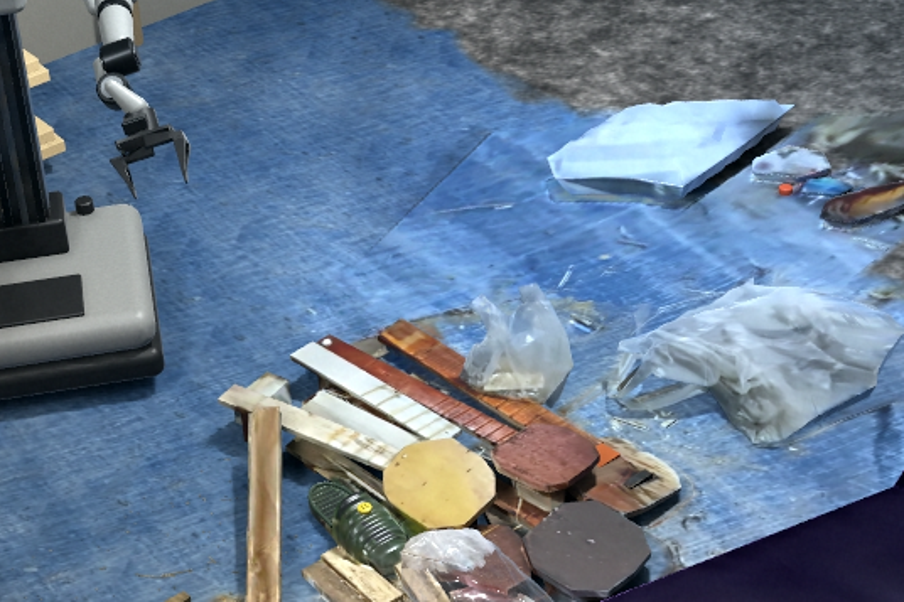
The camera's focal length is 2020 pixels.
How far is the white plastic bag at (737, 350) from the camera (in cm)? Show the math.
True size ≈ 43.0 cm
Opposite edges: (658, 327), (871, 391)
Size in pixels = sqrt((871 - 658)^2 + (391 - 327)^2) = 222 px
Distance = focal length * true size / size in pixels = 2020 * 43.0 / 222 = 391.3 cm
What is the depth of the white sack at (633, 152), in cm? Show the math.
True size ≈ 47.6 cm
Opposite edges: (550, 155), (750, 148)
Size in pixels = sqrt((750 - 550)^2 + (155 - 148)^2) = 200 px
Distance = focal length * true size / size in pixels = 2020 * 47.6 / 200 = 480.8 cm
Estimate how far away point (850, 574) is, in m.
2.716
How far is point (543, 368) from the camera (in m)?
3.983
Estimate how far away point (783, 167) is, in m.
4.672
